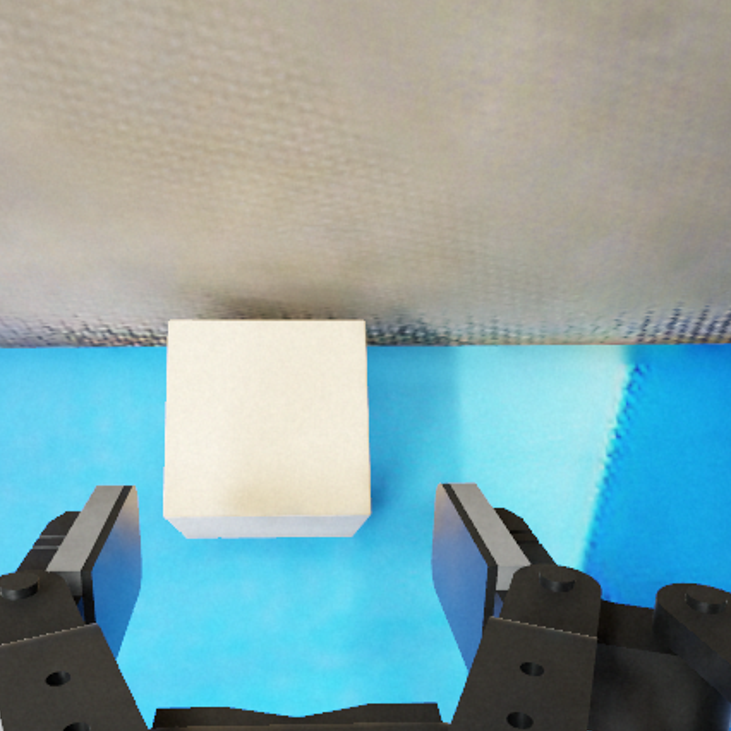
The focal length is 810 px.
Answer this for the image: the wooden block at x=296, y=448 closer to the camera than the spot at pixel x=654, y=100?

nope

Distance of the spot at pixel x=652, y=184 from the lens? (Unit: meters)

Looks like 0.175 meters.

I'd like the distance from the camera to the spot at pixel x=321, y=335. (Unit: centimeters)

Somewhere near 20.1 centimeters.

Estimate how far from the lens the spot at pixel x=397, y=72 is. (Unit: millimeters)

It's about 138 millimeters away.

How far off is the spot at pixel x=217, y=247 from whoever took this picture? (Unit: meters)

Close to 0.190 meters.

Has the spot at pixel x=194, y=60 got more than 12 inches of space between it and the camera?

nope

